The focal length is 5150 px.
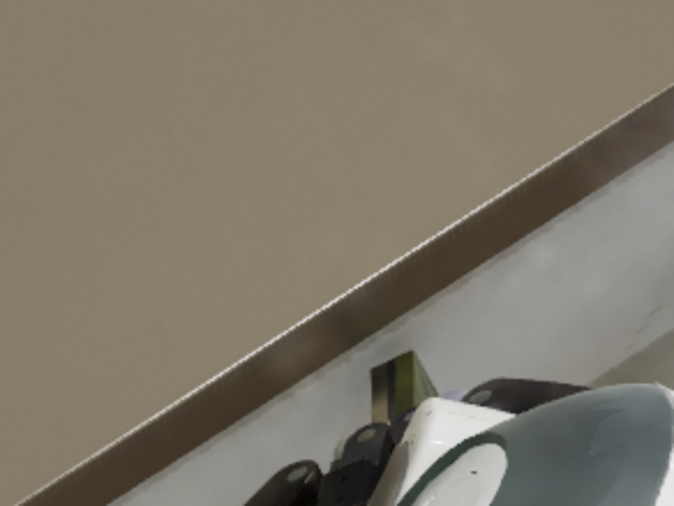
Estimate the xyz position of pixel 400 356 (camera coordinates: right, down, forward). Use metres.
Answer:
(0.016, 0.026, 1.266)

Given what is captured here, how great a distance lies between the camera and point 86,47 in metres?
1.221

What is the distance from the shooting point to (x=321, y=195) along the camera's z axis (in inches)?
47.56

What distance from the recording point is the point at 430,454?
3.448 ft

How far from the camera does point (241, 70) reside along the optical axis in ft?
3.999

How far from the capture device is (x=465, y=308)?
127.7cm

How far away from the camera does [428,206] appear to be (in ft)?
3.960

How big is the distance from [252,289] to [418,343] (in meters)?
0.088

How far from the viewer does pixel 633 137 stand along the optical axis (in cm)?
123.2

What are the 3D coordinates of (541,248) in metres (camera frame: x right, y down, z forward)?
(0.050, -0.001, 1.273)

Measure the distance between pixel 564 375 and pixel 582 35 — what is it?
7.29 inches

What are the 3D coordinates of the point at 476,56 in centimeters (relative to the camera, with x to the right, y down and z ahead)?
(3.3, -4.6, 122.0)

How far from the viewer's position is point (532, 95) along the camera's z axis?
1.217m

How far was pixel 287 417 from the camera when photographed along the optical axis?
4.142ft
